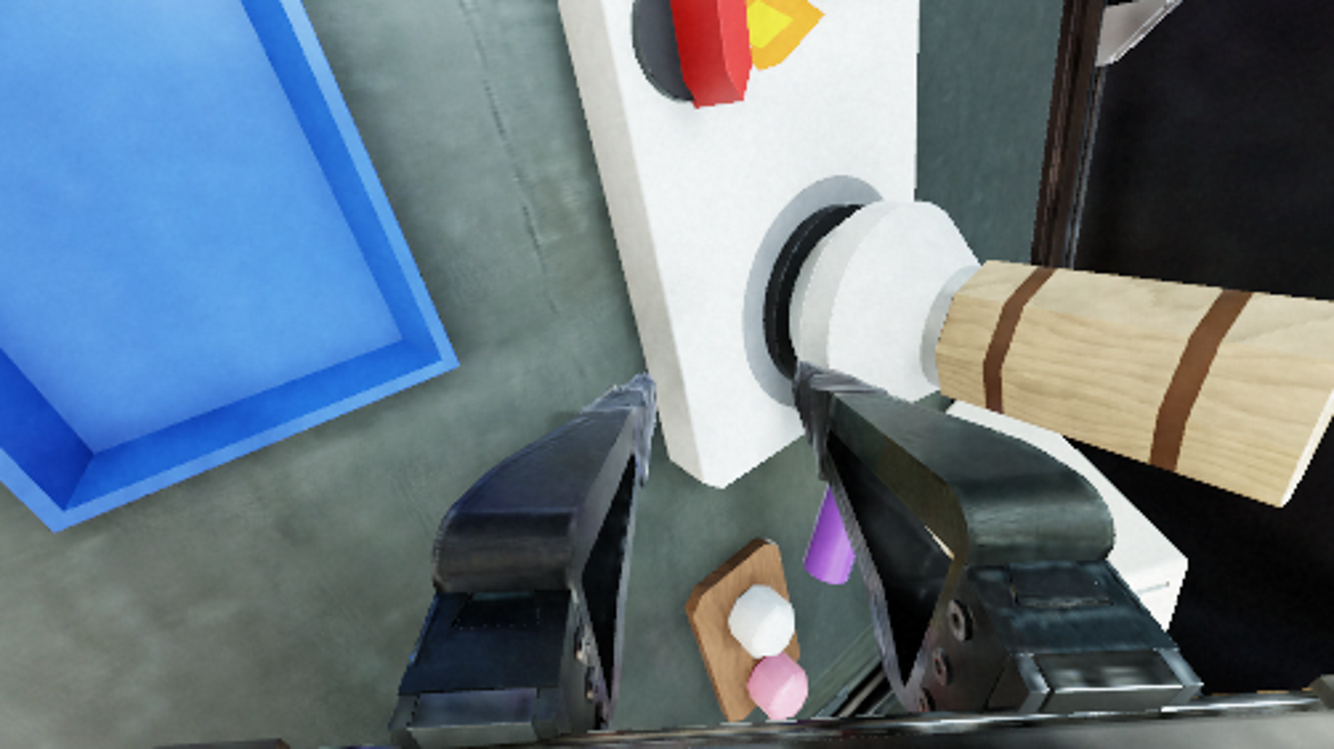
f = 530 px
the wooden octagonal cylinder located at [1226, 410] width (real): 4.2 cm.
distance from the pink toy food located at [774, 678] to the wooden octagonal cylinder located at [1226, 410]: 23.4 cm.
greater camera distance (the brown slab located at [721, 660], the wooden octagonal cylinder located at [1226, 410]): The brown slab.
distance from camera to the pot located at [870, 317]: 16.3 cm.
